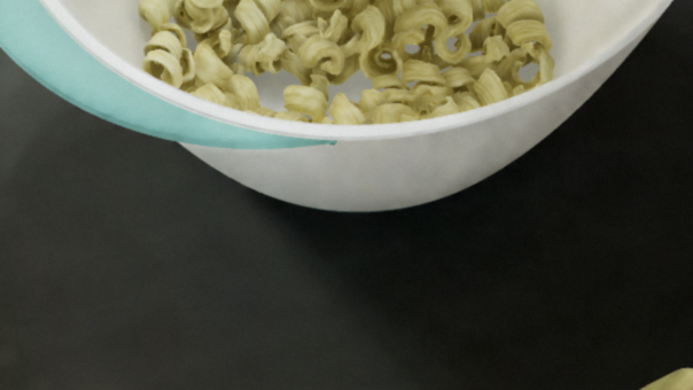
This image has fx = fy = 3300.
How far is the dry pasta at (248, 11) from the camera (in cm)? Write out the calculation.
Physical size: about 1.6 cm
Edge pixels: (236, 6), (269, 22)
Apparent size = sqrt((269 - 236)^2 + (22 - 6)^2) = 37 px
Depth = focal length * physical size / apparent size = 3300 * 1.6 / 37 = 142.7 cm
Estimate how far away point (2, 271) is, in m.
1.38
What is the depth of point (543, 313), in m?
1.38
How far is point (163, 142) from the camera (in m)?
1.42
